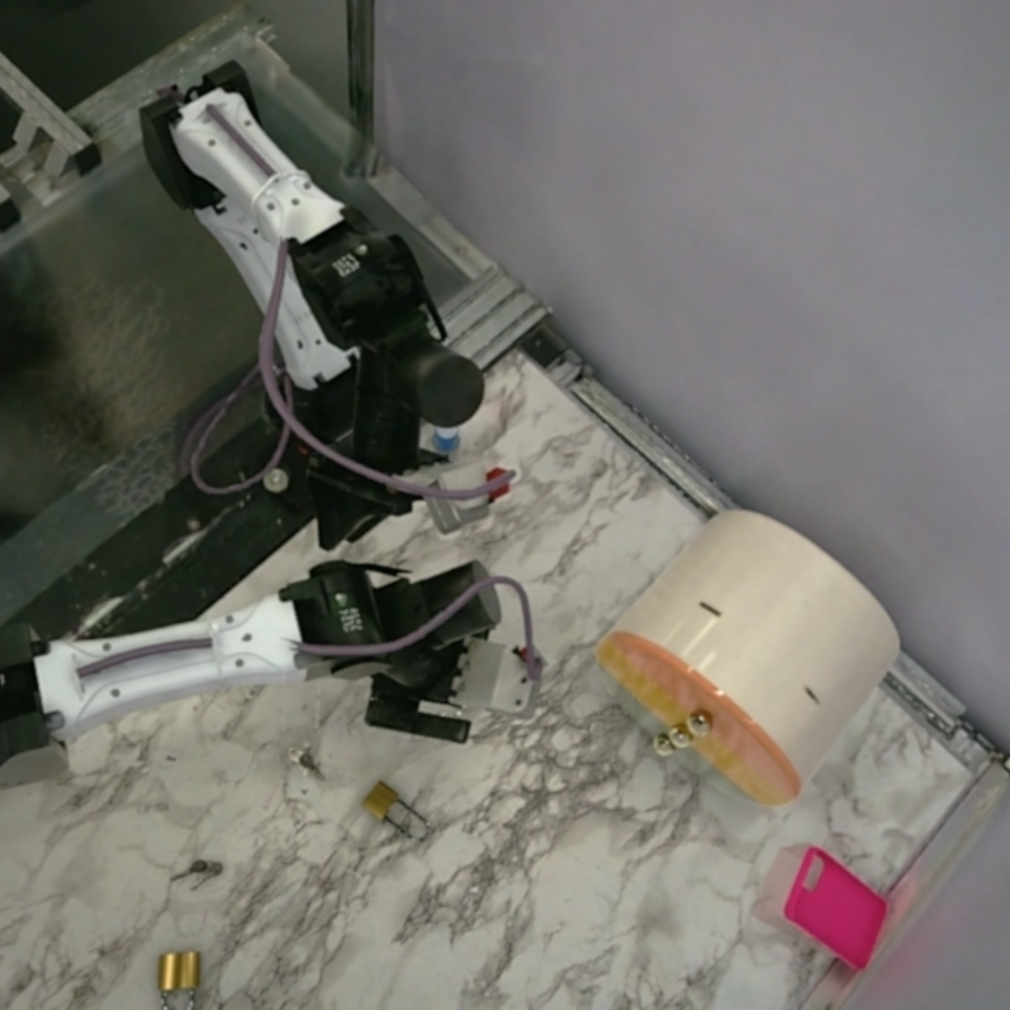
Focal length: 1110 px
the round cabinet located at (751,668) width estimate (cm): 21.5
